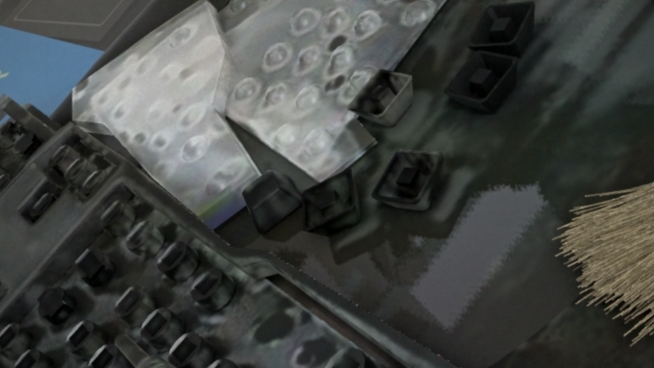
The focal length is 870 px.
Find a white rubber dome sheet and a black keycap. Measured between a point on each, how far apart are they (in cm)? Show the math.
White rubber dome sheet: pixel (185, 126), depth ≈ 32.8 cm
Black keycap: pixel (501, 32), depth ≈ 26.5 cm
Offset across the image ≈ 11.2 cm
Depth offset = 32.8 − 26.5 = 6.3 cm
Distance = √(offset across the image² + depth offset²) = √(11.2² + 6.3²) = 12.9 cm
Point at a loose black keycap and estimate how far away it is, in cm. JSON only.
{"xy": [264, 211], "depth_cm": 27.8}
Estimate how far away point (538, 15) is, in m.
0.275
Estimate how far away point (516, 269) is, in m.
0.220
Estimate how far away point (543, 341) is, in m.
0.202
